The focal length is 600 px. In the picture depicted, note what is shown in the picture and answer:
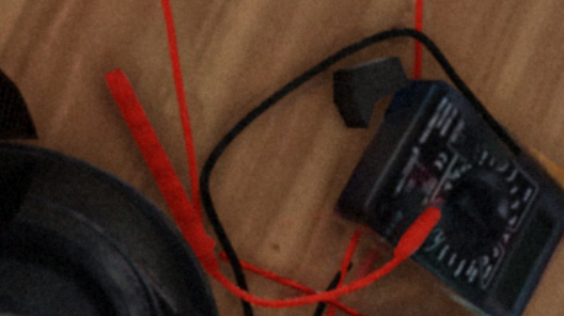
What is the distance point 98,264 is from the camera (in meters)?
0.20

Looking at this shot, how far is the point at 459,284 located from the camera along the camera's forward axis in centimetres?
29.0

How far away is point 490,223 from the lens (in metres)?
0.29

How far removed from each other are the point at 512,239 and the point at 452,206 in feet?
0.16

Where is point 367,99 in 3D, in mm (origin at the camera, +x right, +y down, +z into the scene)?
(36, -25, 267)

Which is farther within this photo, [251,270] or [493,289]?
[493,289]

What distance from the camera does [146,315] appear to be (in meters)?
0.21

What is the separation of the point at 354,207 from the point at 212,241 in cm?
6.7

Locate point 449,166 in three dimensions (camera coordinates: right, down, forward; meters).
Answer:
(0.075, 0.004, 0.281)

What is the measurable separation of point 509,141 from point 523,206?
0.04 meters

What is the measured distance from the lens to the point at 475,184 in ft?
0.95

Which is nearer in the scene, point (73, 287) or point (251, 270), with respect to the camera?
point (73, 287)

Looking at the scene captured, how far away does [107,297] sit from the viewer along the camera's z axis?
19.9cm

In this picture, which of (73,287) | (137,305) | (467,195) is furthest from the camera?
(467,195)

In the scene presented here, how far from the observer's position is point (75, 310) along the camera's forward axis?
0.19m

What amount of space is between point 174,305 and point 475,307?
0.16 meters

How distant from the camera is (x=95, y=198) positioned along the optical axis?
0.20 metres
